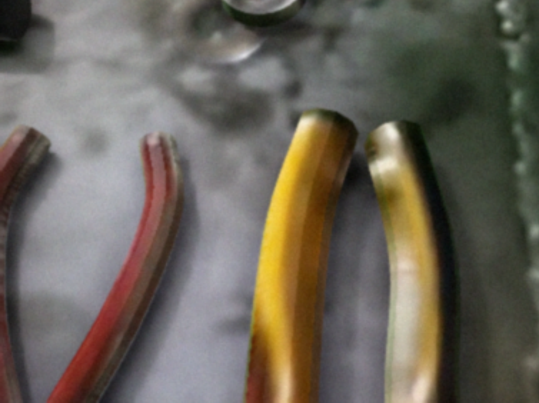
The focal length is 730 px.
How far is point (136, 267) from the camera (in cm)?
18.1
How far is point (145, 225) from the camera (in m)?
0.187
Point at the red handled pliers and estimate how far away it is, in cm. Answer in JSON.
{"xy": [119, 326], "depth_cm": 17.5}
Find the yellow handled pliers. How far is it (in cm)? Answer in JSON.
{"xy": [305, 235], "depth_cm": 17.7}
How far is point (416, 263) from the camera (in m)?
0.173
